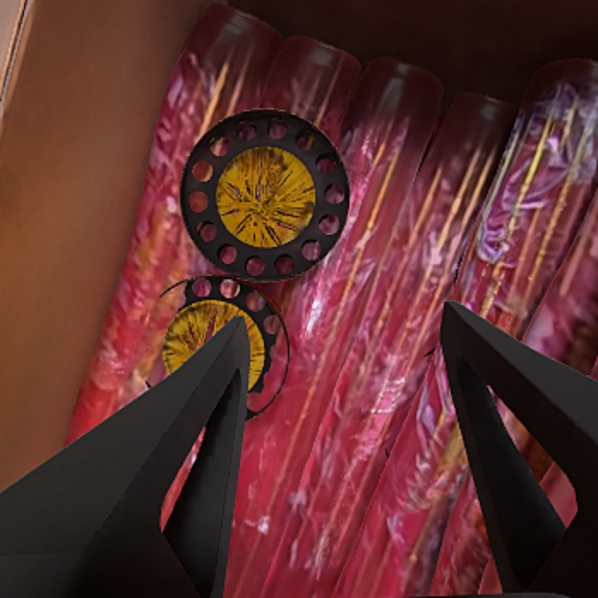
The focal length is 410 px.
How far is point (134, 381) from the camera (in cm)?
42.6
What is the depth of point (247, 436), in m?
0.435
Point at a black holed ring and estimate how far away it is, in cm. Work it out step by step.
Location: (209, 185)
Endpoints: (264, 107), (264, 282)
Apparent span = 282 - 107 = 175 px
Real span ≈ 17.0 cm
Depth = focal length * real span / apparent span = 410 * 17.0 / 175 = 39.8 cm
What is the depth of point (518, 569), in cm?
8.2
